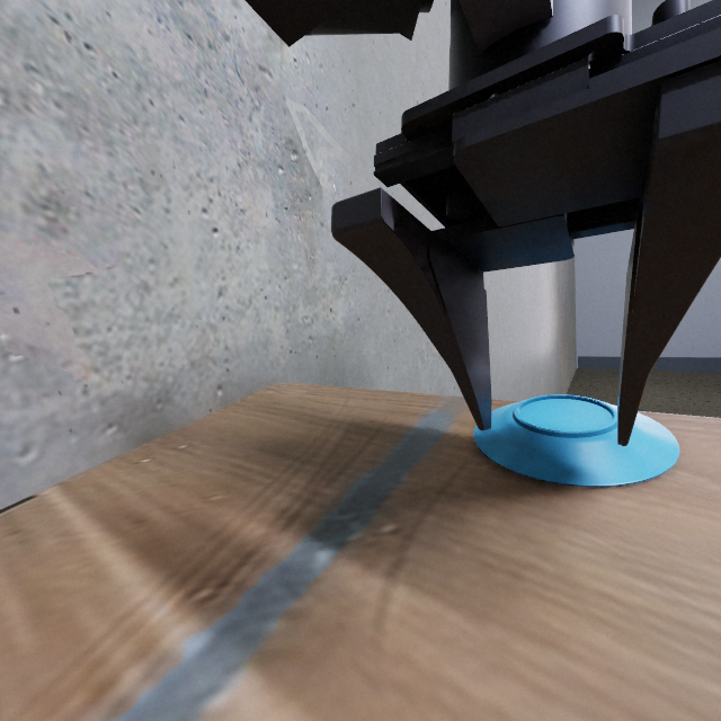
For the spot at (616,21) and the blue round disc seen at (554,435), which is farther from the camera?
The blue round disc seen at (554,435).
Report the point-to-point distance between the blue round disc seen at (554,435) and the spot at (246,230).
33.9cm.
Find the real distance, not the image one, between the spot at (373,576) and the spot at (426,263).
11.5cm.
How much distance separates the camera from the spot at (216,537)?
16.4cm.
Where along the depth axis is the spot at (426,263), counting from the camera?
12.2cm.
Is the spot at (246,230) or the spot at (437,560) the nearer one?
The spot at (437,560).
Tell me the distance between the camera and the spot at (35,488).
24.2cm.
